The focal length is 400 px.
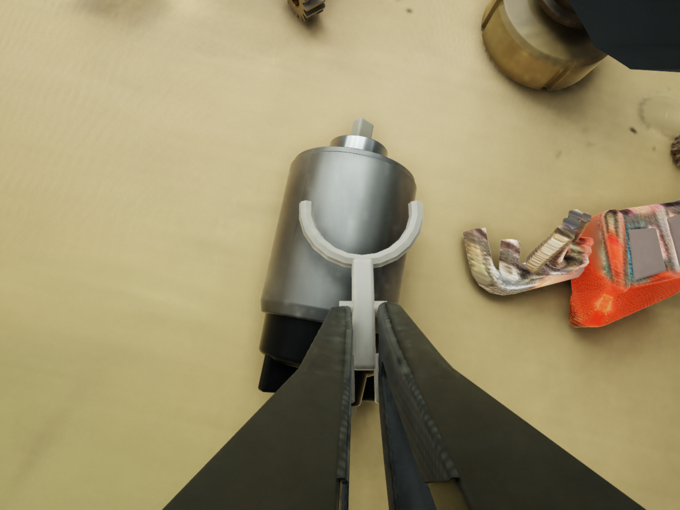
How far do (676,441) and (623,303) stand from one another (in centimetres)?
7.0

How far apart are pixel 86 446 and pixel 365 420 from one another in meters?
0.11

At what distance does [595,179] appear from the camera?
0.633 ft

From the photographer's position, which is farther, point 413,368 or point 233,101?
point 233,101

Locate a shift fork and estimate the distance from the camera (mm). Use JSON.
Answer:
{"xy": [360, 274], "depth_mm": 110}

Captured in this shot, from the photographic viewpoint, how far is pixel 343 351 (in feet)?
0.24

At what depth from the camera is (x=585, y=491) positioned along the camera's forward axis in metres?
0.04

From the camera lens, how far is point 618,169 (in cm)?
19.5

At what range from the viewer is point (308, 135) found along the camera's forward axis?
18.4 cm

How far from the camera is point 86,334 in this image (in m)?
0.16

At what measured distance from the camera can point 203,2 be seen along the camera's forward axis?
191 millimetres

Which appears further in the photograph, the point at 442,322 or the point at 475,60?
the point at 475,60

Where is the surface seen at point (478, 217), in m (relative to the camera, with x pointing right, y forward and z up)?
(0.064, 0.184, 0.017)

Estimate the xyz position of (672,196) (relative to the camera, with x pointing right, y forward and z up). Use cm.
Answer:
(16.2, 19.5, 2.8)

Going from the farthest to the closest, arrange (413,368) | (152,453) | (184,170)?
(184,170) → (152,453) → (413,368)

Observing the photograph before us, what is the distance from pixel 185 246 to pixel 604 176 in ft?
0.65

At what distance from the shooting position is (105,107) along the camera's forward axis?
0.18 m

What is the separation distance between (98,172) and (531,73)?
20.1 cm
